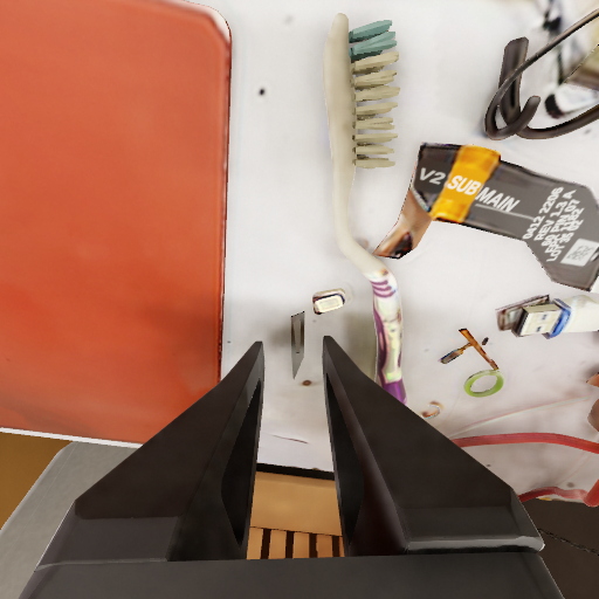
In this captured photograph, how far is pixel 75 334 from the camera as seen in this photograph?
0.408 feet

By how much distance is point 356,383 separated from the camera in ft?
0.243

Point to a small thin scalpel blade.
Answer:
(296, 359)

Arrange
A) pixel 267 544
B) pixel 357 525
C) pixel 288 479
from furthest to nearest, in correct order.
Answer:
pixel 267 544
pixel 288 479
pixel 357 525

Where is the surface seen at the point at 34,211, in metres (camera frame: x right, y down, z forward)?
(-0.089, -0.030, 0.095)

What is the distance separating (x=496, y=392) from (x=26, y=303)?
21.4 centimetres

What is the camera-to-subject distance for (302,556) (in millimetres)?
892

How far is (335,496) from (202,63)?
962 millimetres

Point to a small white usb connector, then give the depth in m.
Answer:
[570,310], 0.105 m

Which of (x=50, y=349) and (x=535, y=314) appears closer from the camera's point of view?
(x=535, y=314)

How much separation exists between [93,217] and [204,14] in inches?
2.68

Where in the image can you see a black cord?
(491, 131)

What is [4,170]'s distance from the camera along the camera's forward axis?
8.8cm

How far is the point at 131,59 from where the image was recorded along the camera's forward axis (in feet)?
0.238

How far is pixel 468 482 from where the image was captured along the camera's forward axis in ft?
0.143

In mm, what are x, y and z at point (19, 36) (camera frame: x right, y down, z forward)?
(-70, -66, 71)

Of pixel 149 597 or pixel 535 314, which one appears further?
pixel 535 314

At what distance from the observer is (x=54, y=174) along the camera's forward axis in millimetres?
89

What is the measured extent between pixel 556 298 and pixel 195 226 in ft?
0.456

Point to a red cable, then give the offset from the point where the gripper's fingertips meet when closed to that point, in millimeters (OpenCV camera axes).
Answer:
(529,438), offset (110, 44, 15)

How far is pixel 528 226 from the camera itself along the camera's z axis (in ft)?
0.310
